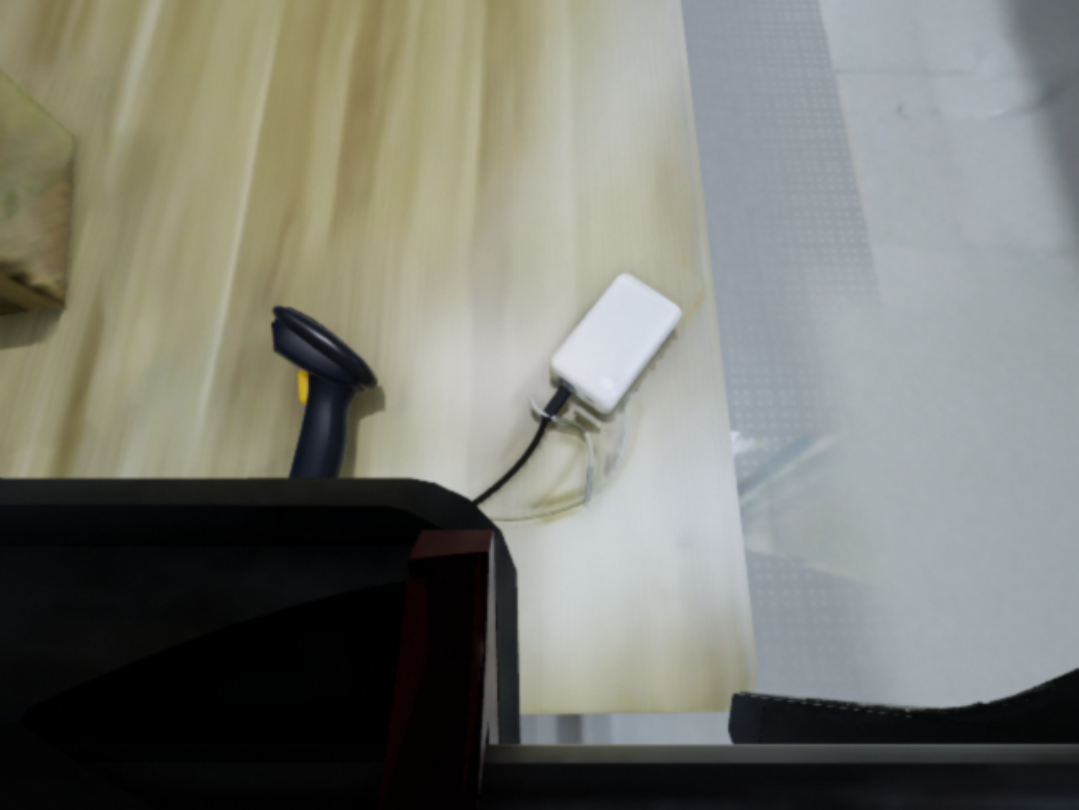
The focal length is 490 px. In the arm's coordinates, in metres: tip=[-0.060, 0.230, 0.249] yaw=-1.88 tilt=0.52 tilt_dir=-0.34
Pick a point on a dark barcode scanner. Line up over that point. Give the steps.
Dark barcode scanner: at (322, 451)
Spot straight below the gripper: (538, 589)
Error right in the picture ≈ -0.163 m
Error up in the picture ≈ 0.101 m
Picture right, in the arm's axes = (cos(yaw), sin(yaw)) = (cos(-1.88), sin(-1.88)) = (-0.304, -0.953)
Picture up, in the arm's axes = (-sin(yaw), cos(yaw)) = (0.953, -0.304)
Move = error right × picture right + error up × picture up = -0.163 × (-0.304, -0.953) + 0.101 × (0.953, -0.304) = (0.146, 0.125) m
Goal = tip + move = (-0.060, 0.230) + (0.146, 0.125) = (0.086, 0.355) m
Distance to move = √(0.146² + 0.125²) = 0.192 m
Lined up before the move (within 0.02 m)? 0.192 ≥ 0.02, so no
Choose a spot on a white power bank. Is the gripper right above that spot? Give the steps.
White power bank: at (621, 331)
Spot straight below the gripper: (538, 589)
Error right in the picture ≈ 0.069 m
Error up in the picture ≈ 0.207 m
Picture right, in the arm's axes = (cos(yaw), sin(yaw)) = (cos(-1.88), sin(-1.88)) = (-0.304, -0.953)
Picture up, in the arm's axes = (-sin(yaw), cos(yaw)) = (0.953, -0.304)
Move = error right × picture right + error up × picture up = 0.069 × (-0.304, -0.953) + 0.207 × (0.953, -0.304) = (0.176, -0.129) m
Goal = tip + move = (-0.060, 0.230) + (0.176, -0.129) = (0.116, 0.101) m
Distance to move = √(0.176² + (-0.129)²) = 0.218 m
Lined up (within 0.02 m)? 0.218 ≥ 0.02, so no
